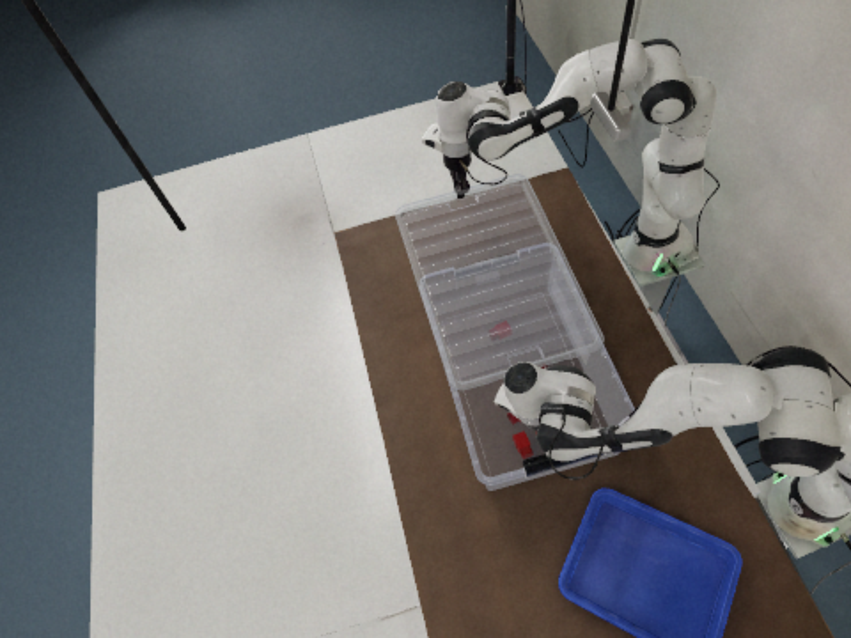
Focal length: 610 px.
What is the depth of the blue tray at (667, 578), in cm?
132.8
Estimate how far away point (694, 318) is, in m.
2.530
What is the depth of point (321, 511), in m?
1.515
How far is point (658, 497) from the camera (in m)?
1.449
